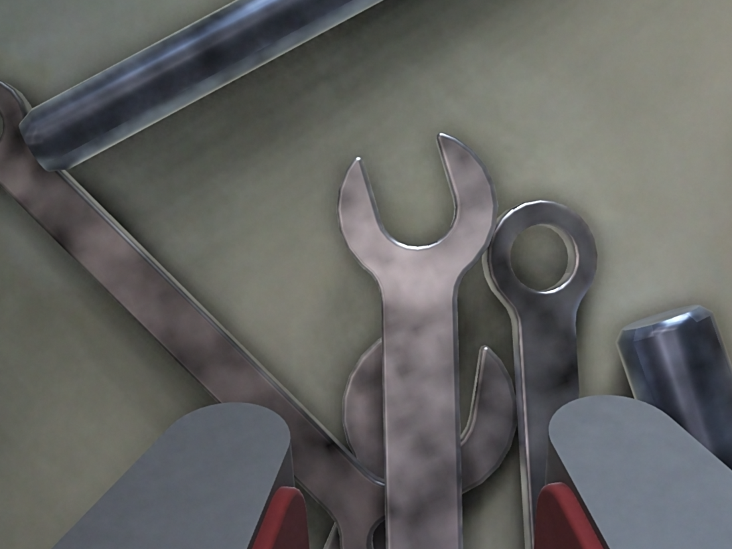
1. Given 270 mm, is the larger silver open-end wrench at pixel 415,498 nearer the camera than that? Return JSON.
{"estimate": true}
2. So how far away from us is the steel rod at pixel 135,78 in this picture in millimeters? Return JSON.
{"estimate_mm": 168}
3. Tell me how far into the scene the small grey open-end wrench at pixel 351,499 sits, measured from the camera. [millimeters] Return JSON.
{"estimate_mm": 174}
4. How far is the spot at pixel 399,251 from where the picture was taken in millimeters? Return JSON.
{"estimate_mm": 169}
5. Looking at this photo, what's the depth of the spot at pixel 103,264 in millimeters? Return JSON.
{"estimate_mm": 178}
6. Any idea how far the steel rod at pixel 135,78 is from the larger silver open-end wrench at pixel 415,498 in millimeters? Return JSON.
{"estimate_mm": 86}
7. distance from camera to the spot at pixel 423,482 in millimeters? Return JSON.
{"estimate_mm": 168}
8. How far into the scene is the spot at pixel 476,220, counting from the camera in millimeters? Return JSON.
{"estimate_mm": 168}
